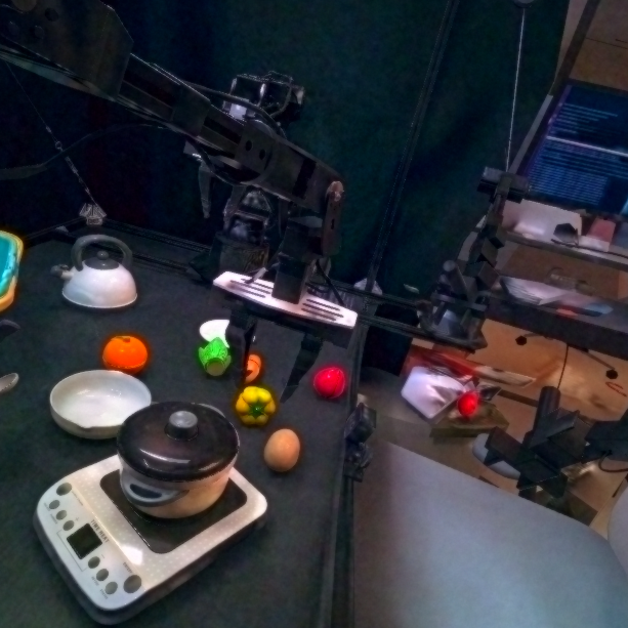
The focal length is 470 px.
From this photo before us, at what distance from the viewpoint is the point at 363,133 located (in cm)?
109.1

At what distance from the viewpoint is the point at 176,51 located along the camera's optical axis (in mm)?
1070

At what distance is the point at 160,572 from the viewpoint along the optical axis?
40.3 cm

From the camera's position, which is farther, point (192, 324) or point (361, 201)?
point (361, 201)

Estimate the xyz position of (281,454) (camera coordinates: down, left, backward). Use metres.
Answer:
(0.168, 0.039, -0.565)

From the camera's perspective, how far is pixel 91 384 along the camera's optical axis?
2.071 feet

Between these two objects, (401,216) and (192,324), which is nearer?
(192,324)

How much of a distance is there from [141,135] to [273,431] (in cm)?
85.7

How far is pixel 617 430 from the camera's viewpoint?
41.2 centimetres

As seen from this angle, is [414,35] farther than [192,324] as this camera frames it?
Yes

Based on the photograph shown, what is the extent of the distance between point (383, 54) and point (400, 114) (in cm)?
12.6

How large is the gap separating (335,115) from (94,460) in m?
0.901

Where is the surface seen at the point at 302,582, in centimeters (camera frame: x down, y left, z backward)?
(26.2, 1.1, -46.1)

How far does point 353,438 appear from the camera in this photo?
0.653m

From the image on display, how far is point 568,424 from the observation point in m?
0.458

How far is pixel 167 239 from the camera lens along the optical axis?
1.226 meters

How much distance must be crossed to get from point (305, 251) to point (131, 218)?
957 millimetres
